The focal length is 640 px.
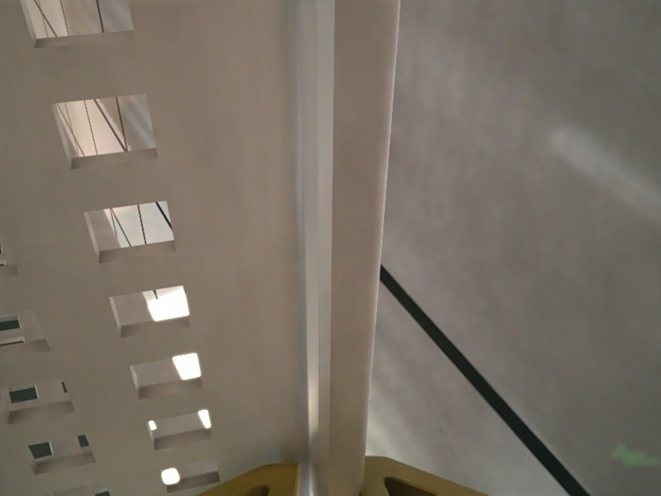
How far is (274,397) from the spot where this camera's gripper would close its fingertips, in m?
0.02

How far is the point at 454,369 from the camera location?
0.11 meters

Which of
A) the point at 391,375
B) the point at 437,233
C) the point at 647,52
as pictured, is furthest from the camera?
the point at 391,375

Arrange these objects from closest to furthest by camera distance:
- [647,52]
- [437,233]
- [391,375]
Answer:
[647,52] < [437,233] < [391,375]

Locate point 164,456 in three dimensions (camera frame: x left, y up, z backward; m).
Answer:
(0.021, -0.027, -0.083)

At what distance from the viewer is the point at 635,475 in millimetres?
77

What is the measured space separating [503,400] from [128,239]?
0.36m

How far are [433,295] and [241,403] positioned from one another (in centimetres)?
4.0

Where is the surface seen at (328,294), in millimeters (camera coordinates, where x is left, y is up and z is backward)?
(0, -4, -52)

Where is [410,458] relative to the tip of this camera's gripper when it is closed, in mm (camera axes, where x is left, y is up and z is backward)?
(-18, -10, -41)

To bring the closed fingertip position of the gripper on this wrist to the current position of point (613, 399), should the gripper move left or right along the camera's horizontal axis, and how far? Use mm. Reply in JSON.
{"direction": "right", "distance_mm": 35}

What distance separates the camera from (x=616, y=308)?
72 millimetres

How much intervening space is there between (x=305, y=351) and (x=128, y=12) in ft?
0.63

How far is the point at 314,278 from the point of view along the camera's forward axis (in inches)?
2.57

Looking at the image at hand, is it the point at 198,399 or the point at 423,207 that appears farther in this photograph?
the point at 423,207

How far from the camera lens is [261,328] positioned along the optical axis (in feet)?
0.24

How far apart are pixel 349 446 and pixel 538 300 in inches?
1.27

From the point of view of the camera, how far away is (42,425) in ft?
0.24

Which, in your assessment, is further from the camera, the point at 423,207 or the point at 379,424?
the point at 379,424

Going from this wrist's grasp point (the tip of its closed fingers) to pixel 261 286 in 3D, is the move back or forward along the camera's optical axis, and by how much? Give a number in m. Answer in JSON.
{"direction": "back", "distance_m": 0.025}

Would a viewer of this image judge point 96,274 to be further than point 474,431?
No

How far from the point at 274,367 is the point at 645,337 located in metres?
0.04

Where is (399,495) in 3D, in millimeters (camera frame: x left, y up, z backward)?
(-9, -31, -80)

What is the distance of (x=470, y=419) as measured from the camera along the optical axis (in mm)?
107

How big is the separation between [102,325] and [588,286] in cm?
5.4

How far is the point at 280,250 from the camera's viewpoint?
65mm

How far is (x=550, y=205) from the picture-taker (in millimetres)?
76
